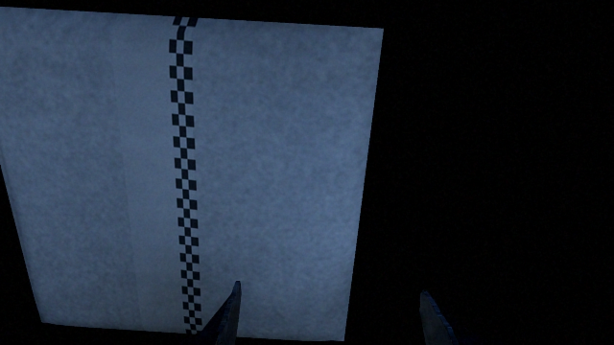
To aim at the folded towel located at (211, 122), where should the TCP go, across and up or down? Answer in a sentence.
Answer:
To point right at the folded towel located at (211, 122), I need to shift 4.0 centimetres to the left and 4.9 centimetres up.
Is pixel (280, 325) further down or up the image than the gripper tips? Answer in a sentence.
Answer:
In the image, pixel (280, 325) appears further down.
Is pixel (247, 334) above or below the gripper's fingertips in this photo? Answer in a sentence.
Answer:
In the photo, pixel (247, 334) is below the gripper's fingertips.
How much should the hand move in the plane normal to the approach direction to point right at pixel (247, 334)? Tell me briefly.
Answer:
Shift 3.3 centimetres to the left and 4.9 centimetres down.
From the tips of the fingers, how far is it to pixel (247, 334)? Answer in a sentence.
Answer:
The straight-line distance between the gripper tips and pixel (247, 334) is 7.2 centimetres.
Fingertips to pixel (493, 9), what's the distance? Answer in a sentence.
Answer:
Measured at the fingertips, my distance to pixel (493, 9) is 10.9 centimetres.
